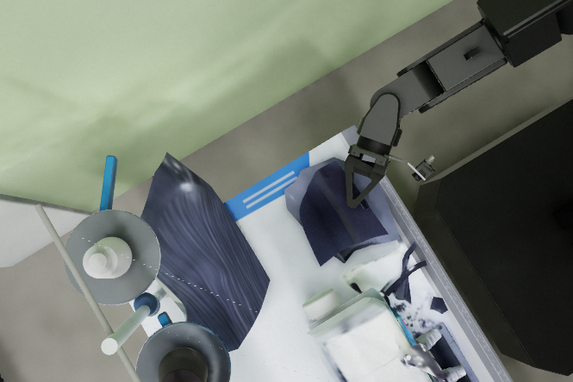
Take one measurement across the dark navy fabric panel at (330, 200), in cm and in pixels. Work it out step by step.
True size: about 15.1 cm
Opposite edges: (316, 170), (351, 245)
Size in the image = sqrt((351 - 316)^2 + (245 - 170)^2) = 83 px
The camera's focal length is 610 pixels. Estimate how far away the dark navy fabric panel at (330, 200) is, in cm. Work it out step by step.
Depth = focal length * true size / size in the image = 610 * 15.1 / 83 = 111.0 cm
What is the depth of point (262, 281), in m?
1.095
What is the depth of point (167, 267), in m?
0.989
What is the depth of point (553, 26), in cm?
89.0
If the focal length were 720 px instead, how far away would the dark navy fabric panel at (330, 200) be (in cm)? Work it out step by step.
Depth = focal length * true size / size in the image = 720 * 15.1 / 83 = 131.0 cm
